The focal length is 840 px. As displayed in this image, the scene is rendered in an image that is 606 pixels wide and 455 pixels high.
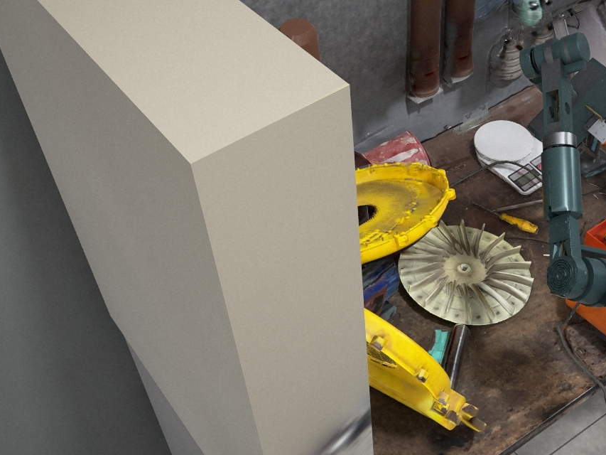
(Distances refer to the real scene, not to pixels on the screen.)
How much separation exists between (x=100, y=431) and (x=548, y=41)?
1.295 meters

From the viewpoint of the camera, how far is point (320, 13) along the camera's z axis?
1.587 meters

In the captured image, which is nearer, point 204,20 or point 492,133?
point 204,20

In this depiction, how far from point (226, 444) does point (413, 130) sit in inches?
38.77

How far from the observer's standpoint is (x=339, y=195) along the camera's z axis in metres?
0.802

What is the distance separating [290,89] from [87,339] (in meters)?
1.143

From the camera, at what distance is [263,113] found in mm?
707

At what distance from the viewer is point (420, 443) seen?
4.843 feet

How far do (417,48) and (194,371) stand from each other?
0.901m

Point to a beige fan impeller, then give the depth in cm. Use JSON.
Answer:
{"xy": [457, 269], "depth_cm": 170.1}

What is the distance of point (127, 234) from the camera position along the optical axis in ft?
3.556

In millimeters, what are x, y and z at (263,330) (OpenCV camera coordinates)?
(-40, 105, 857)

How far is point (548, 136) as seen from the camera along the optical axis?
1204 millimetres

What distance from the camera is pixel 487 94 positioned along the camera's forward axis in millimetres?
2039

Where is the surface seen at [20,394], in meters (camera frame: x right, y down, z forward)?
(-0.570, 0.338, 1.709)

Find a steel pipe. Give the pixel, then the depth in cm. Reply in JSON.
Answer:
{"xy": [452, 371], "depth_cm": 153.7}

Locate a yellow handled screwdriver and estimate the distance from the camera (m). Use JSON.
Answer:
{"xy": [516, 221], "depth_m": 1.800}

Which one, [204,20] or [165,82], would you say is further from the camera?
[204,20]

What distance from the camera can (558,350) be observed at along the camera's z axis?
5.199ft

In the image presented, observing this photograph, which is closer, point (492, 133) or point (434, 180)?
point (434, 180)

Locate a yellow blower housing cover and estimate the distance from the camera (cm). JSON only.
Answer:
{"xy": [415, 208], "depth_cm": 159.0}
